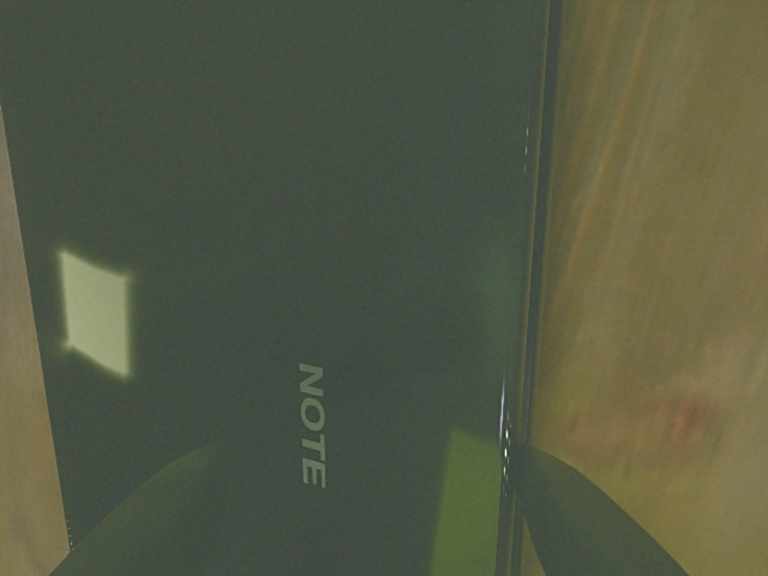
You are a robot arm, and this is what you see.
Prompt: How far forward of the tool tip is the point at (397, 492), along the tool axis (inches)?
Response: Roughly 0.3 in ahead of the tips.

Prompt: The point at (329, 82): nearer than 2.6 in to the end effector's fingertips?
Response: No.

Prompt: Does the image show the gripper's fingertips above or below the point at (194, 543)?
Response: In the image, the gripper's fingertips are above the point at (194, 543).

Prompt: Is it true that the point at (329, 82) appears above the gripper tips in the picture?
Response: Yes.

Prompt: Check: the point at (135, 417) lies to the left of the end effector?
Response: Yes.

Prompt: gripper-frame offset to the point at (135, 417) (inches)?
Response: Move the gripper 3.7 in to the left, 0.5 in down and 2.2 in forward.

